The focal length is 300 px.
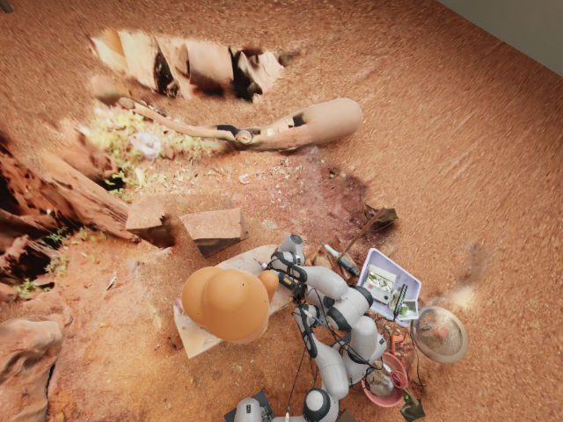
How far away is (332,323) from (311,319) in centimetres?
22.9

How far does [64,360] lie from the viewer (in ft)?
5.528

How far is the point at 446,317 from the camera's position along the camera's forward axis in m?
2.000

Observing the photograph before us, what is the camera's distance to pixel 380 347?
4.639 feet

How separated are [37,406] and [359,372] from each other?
1.567 metres

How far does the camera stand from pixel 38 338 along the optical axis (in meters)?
1.452

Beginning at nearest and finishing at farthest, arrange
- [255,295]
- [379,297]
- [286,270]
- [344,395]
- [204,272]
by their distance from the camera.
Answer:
[255,295], [204,272], [344,395], [286,270], [379,297]

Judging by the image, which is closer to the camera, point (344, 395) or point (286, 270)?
point (344, 395)

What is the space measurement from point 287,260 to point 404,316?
722 millimetres

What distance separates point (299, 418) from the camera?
119.6 cm

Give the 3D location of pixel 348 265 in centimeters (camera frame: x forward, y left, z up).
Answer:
(208.5, -46.6, -38.1)

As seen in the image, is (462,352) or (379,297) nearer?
(379,297)

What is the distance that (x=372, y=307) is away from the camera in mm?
1609

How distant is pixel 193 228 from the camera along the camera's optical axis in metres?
2.008

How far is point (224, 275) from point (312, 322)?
2.386ft

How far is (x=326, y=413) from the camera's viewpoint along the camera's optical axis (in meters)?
1.142

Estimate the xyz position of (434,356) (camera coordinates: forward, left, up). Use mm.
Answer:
(1852, -939, -895)
